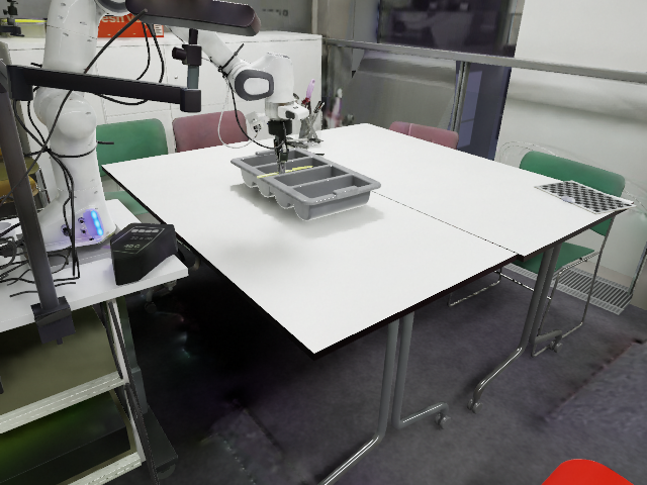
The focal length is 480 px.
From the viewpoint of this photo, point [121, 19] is 2.68 m away.
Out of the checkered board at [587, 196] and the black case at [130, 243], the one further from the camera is the checkered board.
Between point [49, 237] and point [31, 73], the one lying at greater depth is point [49, 237].
